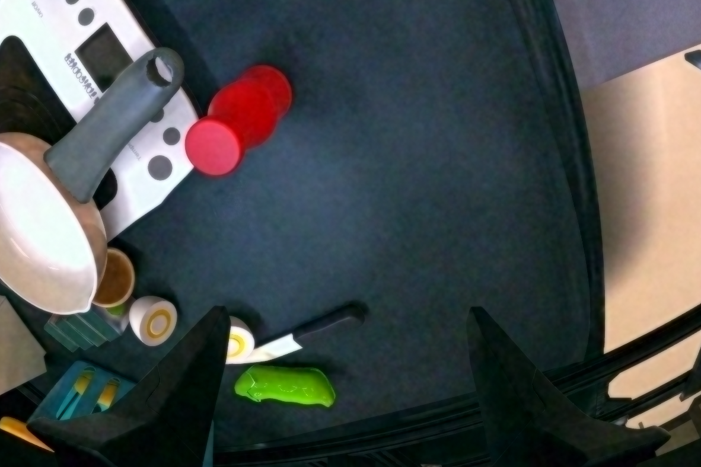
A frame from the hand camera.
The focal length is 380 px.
The off-center distance of the point at (391,171) from the gripper centerline is 0.9 inches to the right.
In the pointing direction, the distance still to close between the jaws and the toy knife is 3.2 inches.
Ignoring sideways offset, the red container is ahead of the fingertips along the tool axis by 1.6 inches.
Measured left/right from the fingertips, the red container sits 1.5 inches to the left.
The lateral shift required before the jaws line up with the toy frying pan seen at (39,201) is 7.4 inches to the left.
The point at (255,211) lies ahead of the gripper tips, along the gripper axis, by 3.8 inches.
Of the two candidates, the green long vegetable and the point at (467,397), the one nearest the TCP is the green long vegetable.
